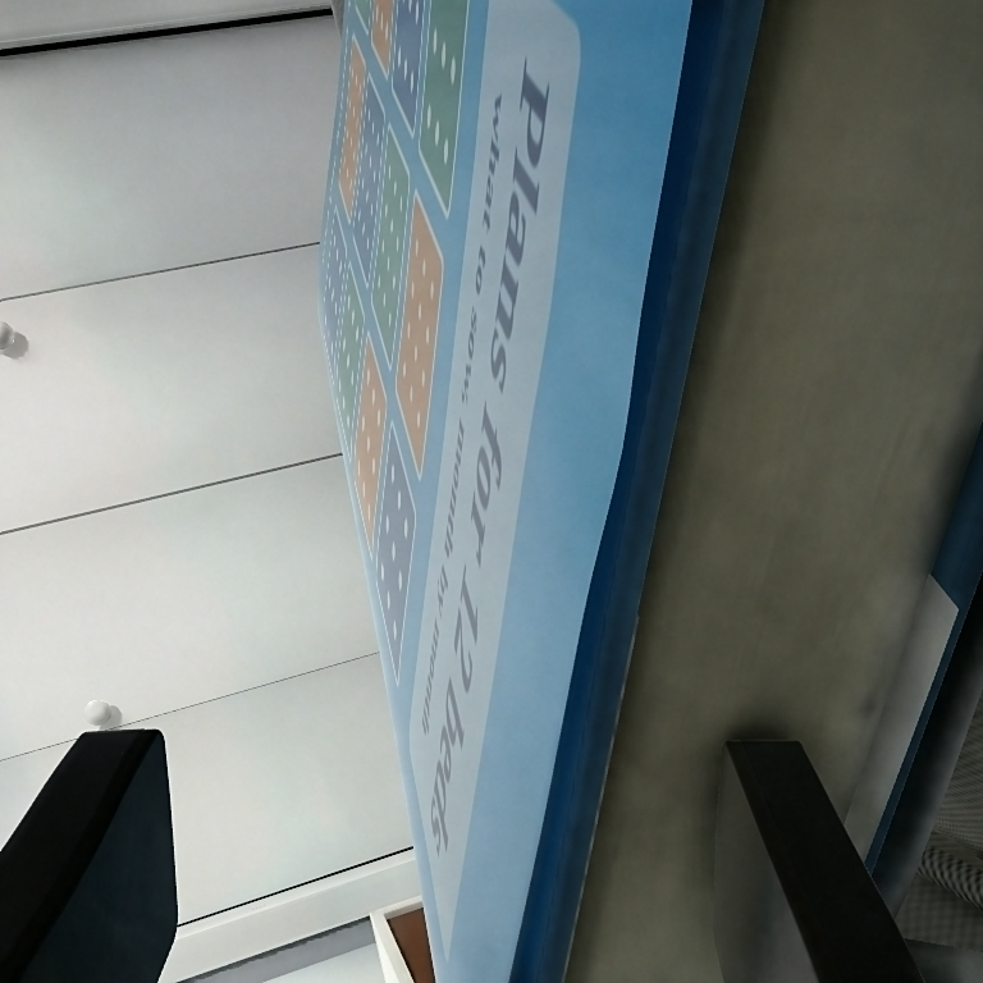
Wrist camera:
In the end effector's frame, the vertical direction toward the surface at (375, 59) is up.
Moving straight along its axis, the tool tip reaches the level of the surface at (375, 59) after 14.0 centimetres.
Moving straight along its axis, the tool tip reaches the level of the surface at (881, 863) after 0.6 centimetres.
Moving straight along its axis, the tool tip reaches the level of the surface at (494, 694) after 1.4 centimetres.
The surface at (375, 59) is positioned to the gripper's left.
